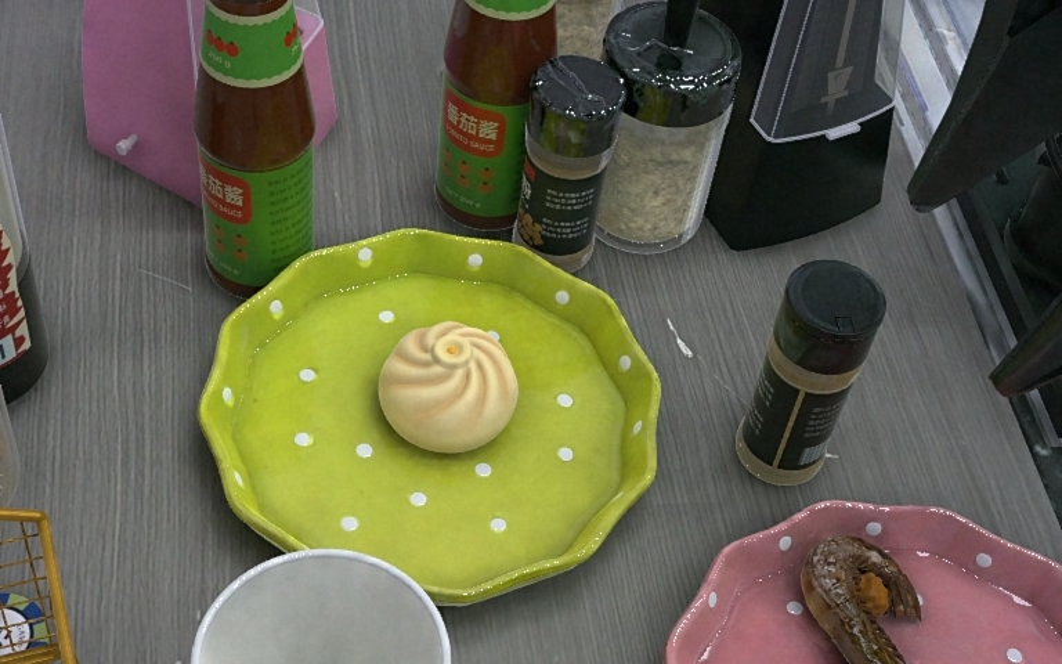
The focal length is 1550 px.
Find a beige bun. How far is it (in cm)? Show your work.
Pixel: (477, 386)
Edges: (381, 405), (514, 370)
Size in pixels = √((514 - 381)² + (405 - 370)²) = 138 px
Real size ≈ 5.9 cm
Depth = focal length · real size / size in pixels = 1550 · 5.9 / 138 = 66.3 cm
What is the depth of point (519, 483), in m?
0.661
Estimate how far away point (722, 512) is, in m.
0.672
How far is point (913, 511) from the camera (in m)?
0.652
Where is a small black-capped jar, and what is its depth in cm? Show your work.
Pixel: (776, 433)
Edges: (751, 398), (833, 429)
Size in pixels = √((833 - 751)² + (429 - 398)²) = 88 px
Real size ≈ 3.7 cm
Depth = focal length · real size / size in pixels = 1550 · 3.7 / 88 = 65.2 cm
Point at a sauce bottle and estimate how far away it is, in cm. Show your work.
Pixel: (270, 87)
Edges: (198, 150), (313, 150)
Size in pixels = 313 - 198 = 115 px
Real size ≈ 4.9 cm
Depth = focal length · real size / size in pixels = 1550 · 4.9 / 115 = 66.0 cm
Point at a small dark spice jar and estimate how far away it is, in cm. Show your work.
Pixel: (555, 143)
Edges: (527, 154), (605, 171)
Size in pixels = √((605 - 527)² + (171 - 154)²) = 80 px
Real size ≈ 3.7 cm
Depth = focal length · real size / size in pixels = 1550 · 3.7 / 80 = 71.7 cm
